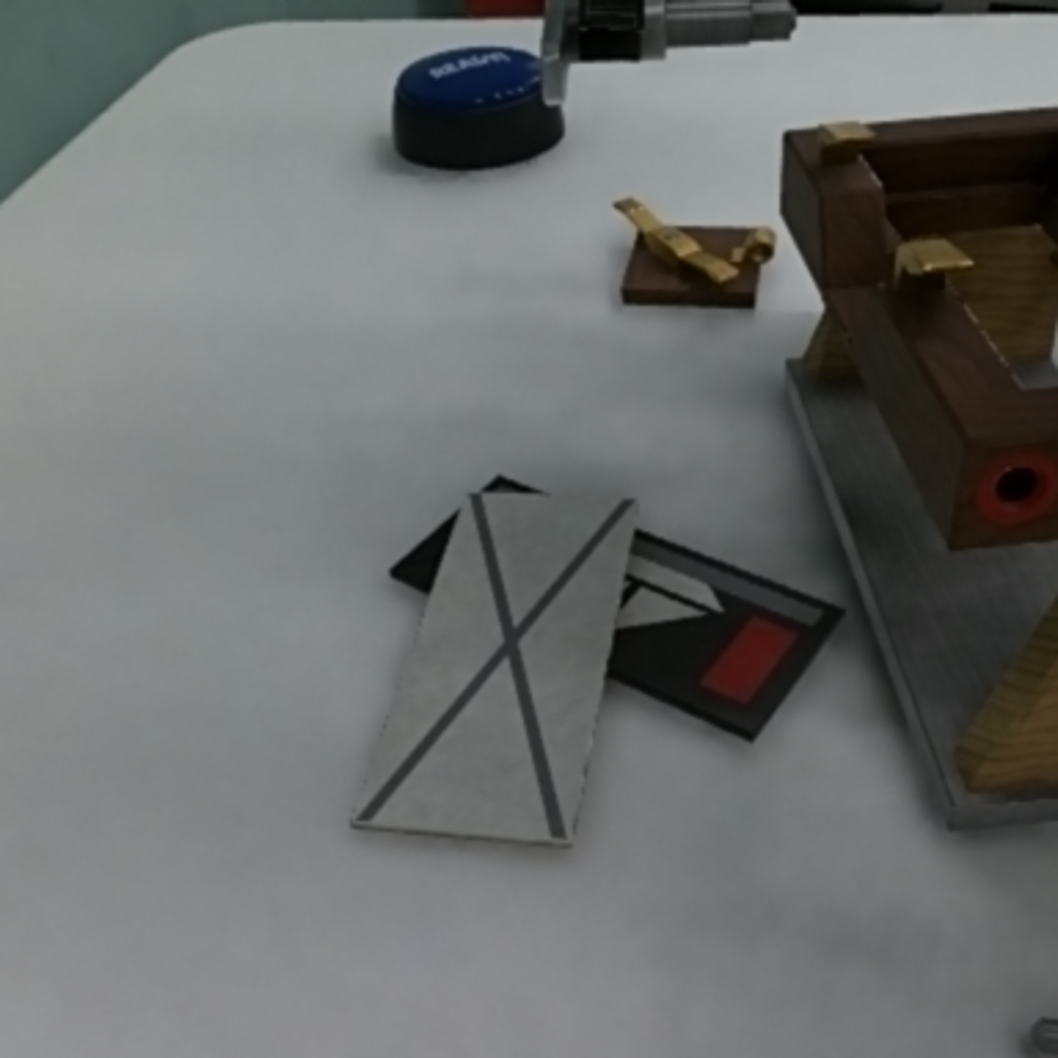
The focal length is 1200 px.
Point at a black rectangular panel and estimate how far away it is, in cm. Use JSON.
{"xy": [679, 596], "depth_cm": 35.0}
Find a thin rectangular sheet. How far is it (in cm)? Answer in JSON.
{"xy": [505, 648], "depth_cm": 33.5}
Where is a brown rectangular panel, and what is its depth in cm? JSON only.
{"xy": [737, 260], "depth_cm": 48.7}
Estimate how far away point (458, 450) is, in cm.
41.7
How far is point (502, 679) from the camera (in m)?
0.327
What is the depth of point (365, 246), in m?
0.535
